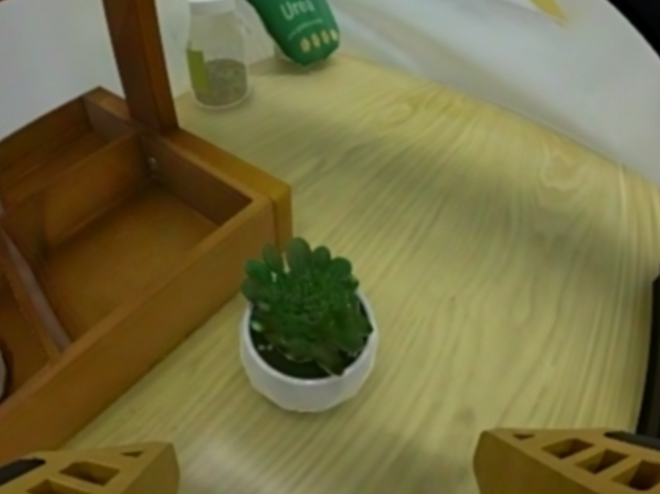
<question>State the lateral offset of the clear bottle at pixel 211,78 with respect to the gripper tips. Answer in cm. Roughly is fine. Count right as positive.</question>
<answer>-9</answer>
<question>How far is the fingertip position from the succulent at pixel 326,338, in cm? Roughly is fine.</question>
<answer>5</answer>
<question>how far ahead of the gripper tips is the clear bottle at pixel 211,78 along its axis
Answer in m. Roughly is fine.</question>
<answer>0.28</answer>
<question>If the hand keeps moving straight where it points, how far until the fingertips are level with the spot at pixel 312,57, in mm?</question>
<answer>355</answer>
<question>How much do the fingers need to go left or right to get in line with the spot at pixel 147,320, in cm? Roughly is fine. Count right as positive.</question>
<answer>-8</answer>
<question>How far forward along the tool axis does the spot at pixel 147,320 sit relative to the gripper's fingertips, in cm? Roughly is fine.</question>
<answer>7</answer>
